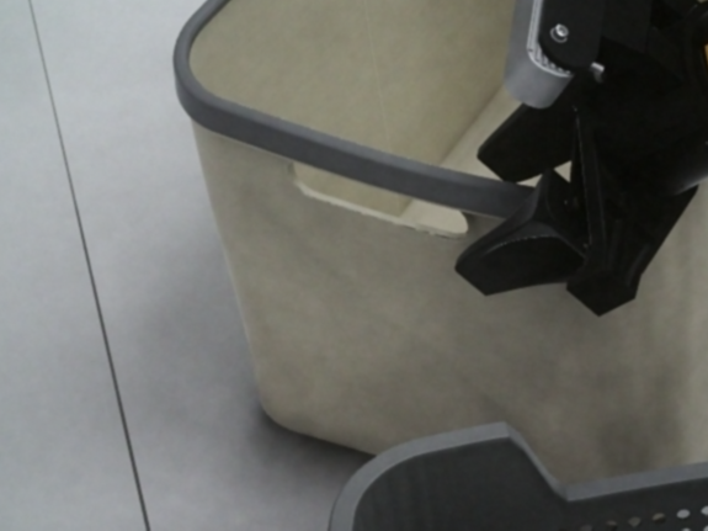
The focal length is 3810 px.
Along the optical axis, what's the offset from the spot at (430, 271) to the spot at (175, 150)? The spot at (175, 150) sits deeper in the scene than the spot at (430, 271), by 0.3 m.
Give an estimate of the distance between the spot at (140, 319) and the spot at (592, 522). Straight-line distance, the spot at (140, 319) to the spot at (592, 522): 0.4 m.
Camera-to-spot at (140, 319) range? The spot at (140, 319) sits 1.9 m from the camera.
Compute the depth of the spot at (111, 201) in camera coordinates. The range from the camera to the spot at (111, 201) is 1.9 m.
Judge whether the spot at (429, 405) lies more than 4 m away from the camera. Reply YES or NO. NO.
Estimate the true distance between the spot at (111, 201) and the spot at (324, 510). The straight-line distance between the spot at (111, 201) and the spot at (324, 510) is 0.3 m.
